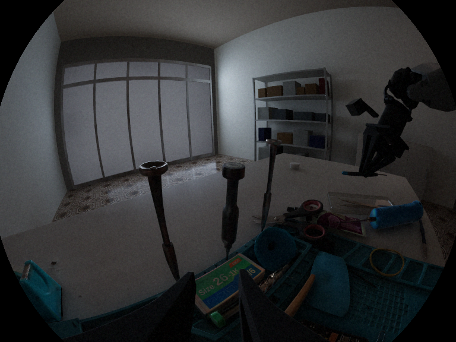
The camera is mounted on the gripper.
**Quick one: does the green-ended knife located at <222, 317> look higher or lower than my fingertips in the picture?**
lower

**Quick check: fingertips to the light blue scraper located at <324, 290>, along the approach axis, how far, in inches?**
1.0 inches

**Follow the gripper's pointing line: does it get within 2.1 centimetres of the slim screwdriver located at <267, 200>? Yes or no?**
no

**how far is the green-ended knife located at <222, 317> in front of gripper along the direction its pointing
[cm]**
0.7 centimetres

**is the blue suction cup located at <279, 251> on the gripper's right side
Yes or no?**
yes

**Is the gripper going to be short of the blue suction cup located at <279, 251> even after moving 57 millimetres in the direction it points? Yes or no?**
yes

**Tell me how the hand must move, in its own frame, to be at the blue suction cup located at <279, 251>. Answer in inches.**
right 2.6 inches, down 2.1 inches, forward 3.4 inches

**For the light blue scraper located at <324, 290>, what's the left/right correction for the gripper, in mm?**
right 99 millimetres

